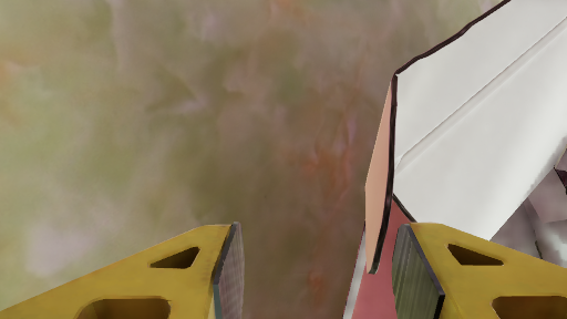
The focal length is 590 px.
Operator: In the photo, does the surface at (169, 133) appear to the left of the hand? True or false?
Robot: true
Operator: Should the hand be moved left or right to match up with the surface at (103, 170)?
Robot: left
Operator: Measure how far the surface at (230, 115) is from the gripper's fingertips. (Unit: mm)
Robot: 135 mm
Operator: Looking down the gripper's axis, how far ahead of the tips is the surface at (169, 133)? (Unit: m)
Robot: 0.098 m
